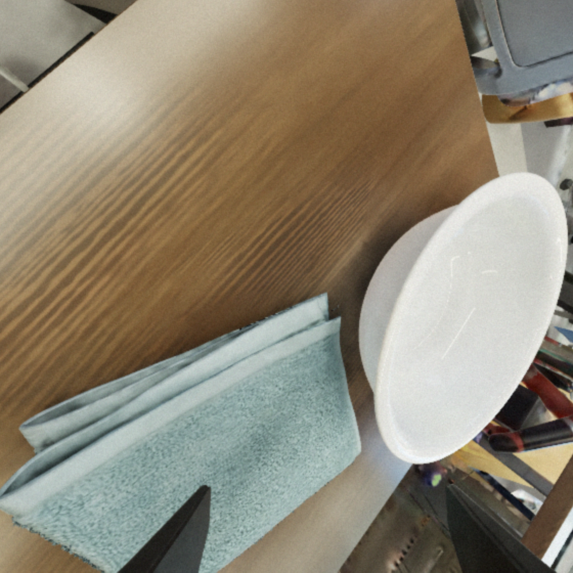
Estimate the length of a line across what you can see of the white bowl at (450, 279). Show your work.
True span ≈ 18.0 cm
Edges: (388, 448), (526, 171)
Span in pixels = √((526 - 388)² + (448 - 171)²) = 309 px
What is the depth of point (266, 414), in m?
0.176
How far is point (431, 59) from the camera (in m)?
0.188
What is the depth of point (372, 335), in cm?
16.4
